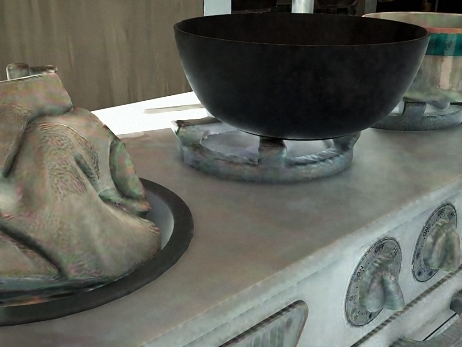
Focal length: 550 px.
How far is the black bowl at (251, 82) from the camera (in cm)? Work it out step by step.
Physical span ≈ 14.1 cm
Edges: (186, 76), (414, 76)
Span in the image = 414 - 186 = 228 px
Depth = focal length · physical span / span in the image = 550 · 14.1 / 228 = 34.0 cm
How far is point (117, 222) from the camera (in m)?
0.264
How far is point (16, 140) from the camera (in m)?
0.263
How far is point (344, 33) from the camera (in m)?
0.440
